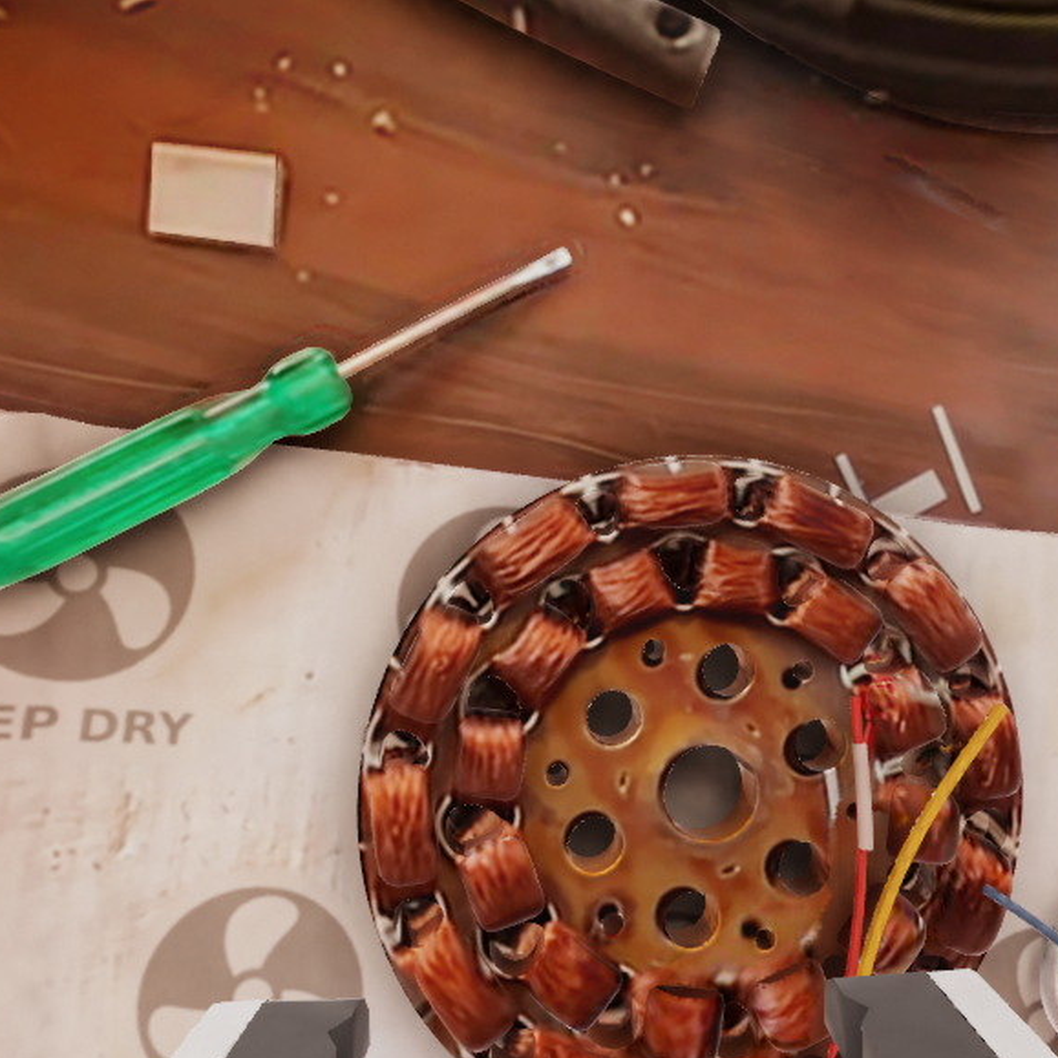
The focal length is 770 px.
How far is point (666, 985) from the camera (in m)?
0.15
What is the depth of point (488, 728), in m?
0.14
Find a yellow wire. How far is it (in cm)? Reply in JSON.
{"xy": [903, 865], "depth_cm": 14.3}
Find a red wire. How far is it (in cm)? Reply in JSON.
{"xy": [865, 845], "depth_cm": 14.2}
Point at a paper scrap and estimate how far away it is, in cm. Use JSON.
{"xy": [220, 203], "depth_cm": 16.4}
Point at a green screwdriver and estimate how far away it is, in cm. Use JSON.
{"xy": [59, 510], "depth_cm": 14.2}
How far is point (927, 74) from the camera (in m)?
0.18
